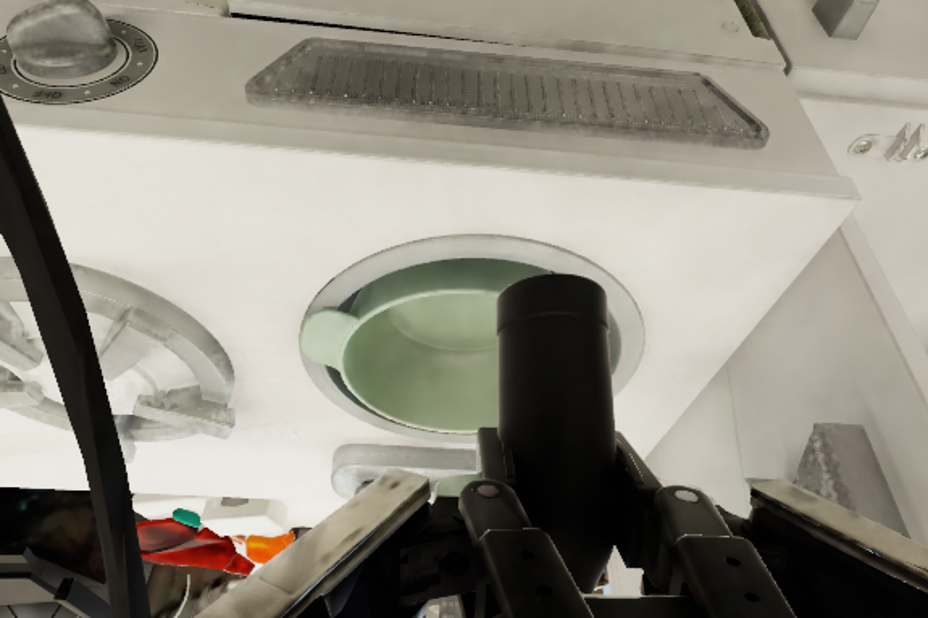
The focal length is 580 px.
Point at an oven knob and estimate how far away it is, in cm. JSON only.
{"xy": [50, 28], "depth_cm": 20.4}
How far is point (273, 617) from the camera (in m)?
0.081
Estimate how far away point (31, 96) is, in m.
0.202
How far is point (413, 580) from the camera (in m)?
0.118
